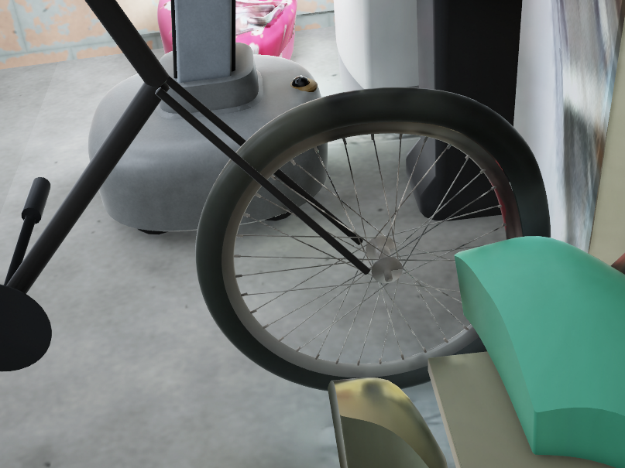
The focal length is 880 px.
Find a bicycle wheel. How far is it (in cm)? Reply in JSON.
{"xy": [494, 135], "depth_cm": 122.5}
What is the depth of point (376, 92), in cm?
120.4
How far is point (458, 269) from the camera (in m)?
1.051
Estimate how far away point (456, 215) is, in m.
1.967
